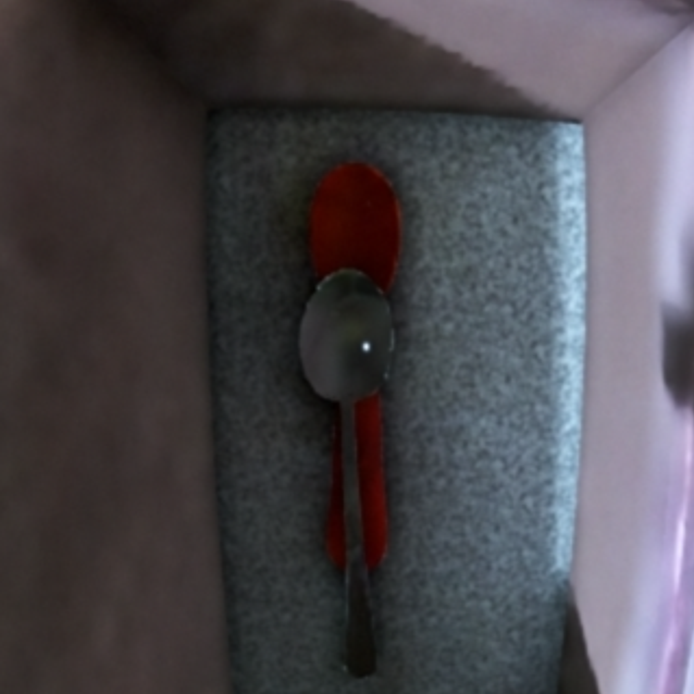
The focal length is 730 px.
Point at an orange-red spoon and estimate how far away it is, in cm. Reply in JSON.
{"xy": [349, 194], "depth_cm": 27.5}
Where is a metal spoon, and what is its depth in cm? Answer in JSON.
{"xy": [349, 340], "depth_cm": 27.7}
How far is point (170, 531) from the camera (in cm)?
23.1
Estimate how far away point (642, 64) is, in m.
0.20
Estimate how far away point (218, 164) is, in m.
0.28
